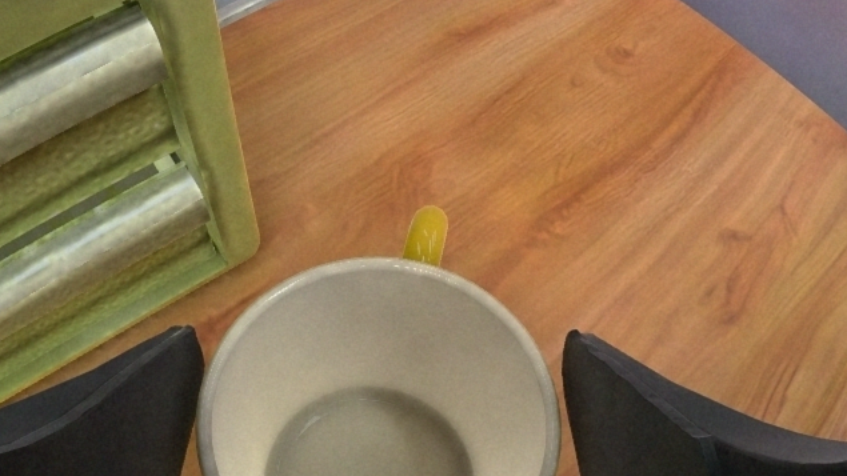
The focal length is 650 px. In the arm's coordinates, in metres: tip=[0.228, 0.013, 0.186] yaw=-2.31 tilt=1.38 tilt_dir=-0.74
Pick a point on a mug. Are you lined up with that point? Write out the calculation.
Mug: pixel (339, 447)
Where the gripper would land if lowered vertically: (371, 431)
Offset right in the picture ≈ -0.011 m
Offset up in the picture ≈ -0.006 m
Picture right, in the arm's axes = (cos(yaw), sin(yaw)) = (cos(-2.31), sin(-2.31)) = (-0.674, -0.739)
Picture up, in the arm's axes = (-sin(yaw), cos(yaw)) = (0.739, -0.674)
Move = offset right × picture right + offset up × picture up = -0.011 × (-0.674, -0.739) + (-0.006) × (0.739, -0.674) = (0.003, 0.012) m
New position = tip + move = (0.228, 0.013) + (0.003, 0.012) = (0.231, 0.025) m
Length of the move = √(0.003² + 0.012²) = 0.012 m
Lined up (within 0.02 m)? 0.012 < 0.02, so yes
